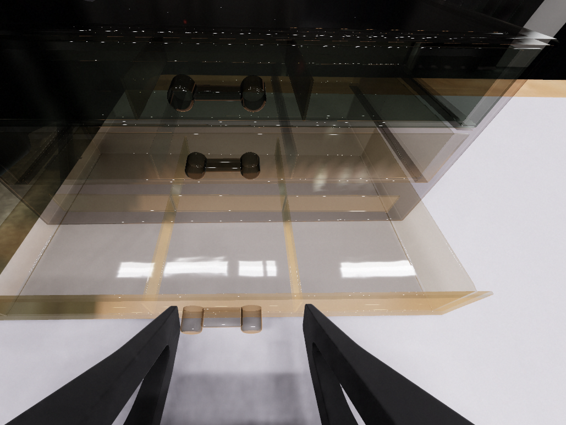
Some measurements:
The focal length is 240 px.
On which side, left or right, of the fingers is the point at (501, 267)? right
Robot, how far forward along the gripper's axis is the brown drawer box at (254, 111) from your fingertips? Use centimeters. about 1.3 cm
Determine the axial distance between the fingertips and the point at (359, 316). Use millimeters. about 12 mm
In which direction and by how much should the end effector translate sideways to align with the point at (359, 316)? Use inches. right 2.4 in
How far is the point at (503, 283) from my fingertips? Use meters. about 0.152 m
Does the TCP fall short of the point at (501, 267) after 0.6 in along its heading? yes
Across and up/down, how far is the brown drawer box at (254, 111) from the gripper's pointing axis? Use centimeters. right 0.6 cm / up 8.4 cm
